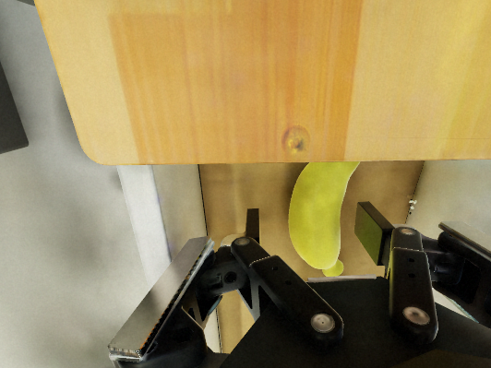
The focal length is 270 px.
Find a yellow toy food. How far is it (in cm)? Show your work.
Position in the image: (306, 238)
Edges: (288, 210), (339, 218)
Apparent span = sqrt((339 - 288)^2 + (218 - 210)^2) = 52 px
Real span: about 3.0 cm
Depth = focal length * real span / apparent span = 270 * 3.0 / 52 = 15.6 cm
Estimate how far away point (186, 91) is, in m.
0.072
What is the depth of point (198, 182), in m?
0.166
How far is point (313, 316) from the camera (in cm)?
7.7
